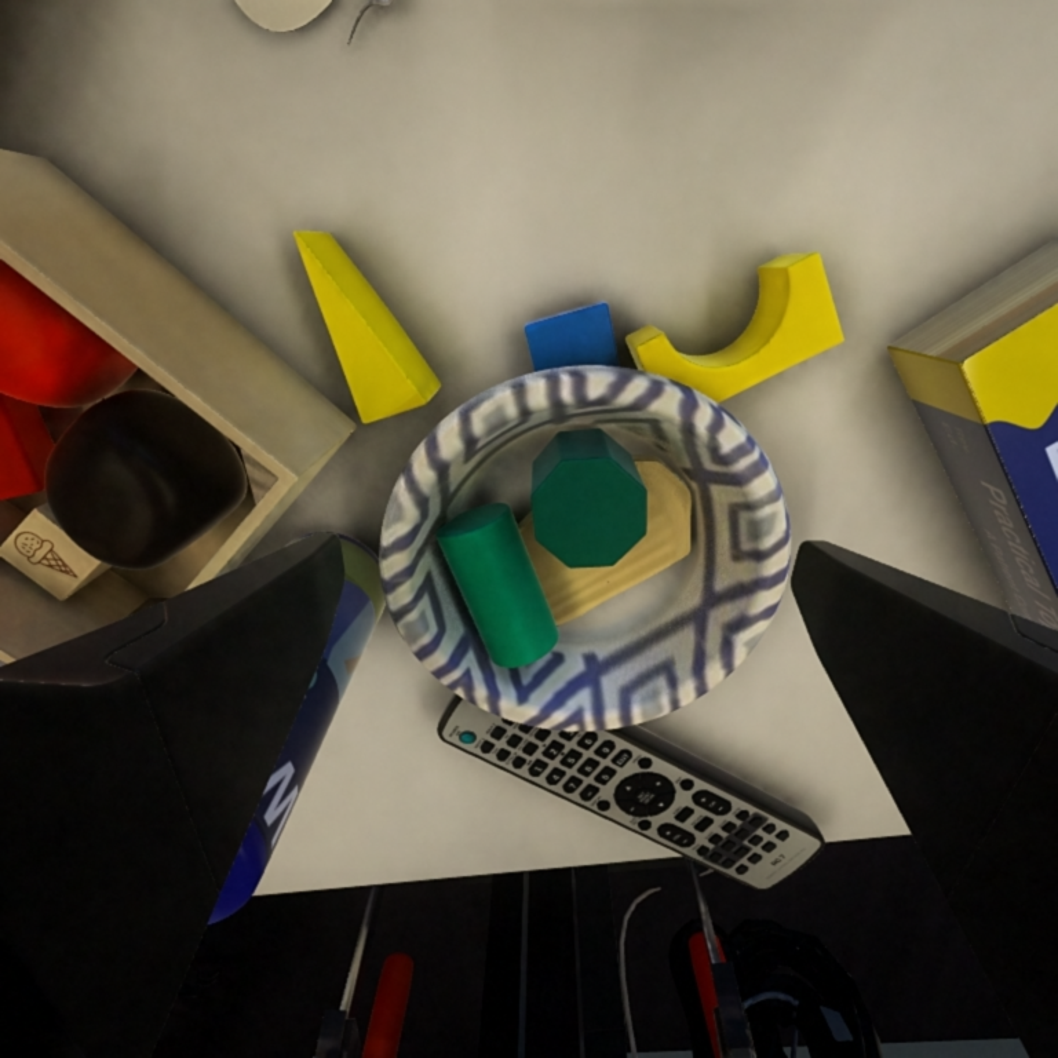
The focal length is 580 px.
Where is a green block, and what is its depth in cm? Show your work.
Pixel: (484, 555)
Edges: (468, 509), (530, 663)
Size in pixels = sqrt((530 - 468)^2 + (663 - 509)^2) = 166 px
Actual size: about 6.5 cm
Distance from the camera = focal length * actual size / size in pixels = 580 * 6.5 / 166 = 22.7 cm
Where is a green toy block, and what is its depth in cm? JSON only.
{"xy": [580, 513], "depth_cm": 18.9}
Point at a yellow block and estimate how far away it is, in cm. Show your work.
Pixel: (365, 335)
Edges: (346, 254), (404, 411)
Size in pixels = sqrt((404 - 346)^2 + (411 - 254)^2) = 167 px
Actual size: about 5.9 cm
Distance from the camera = focal length * actual size / size in pixels = 580 * 5.9 / 167 = 20.5 cm
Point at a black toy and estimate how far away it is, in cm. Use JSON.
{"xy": [186, 473], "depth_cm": 19.1}
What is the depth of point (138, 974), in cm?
6.2
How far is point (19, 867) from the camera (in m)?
0.048
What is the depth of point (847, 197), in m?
0.193
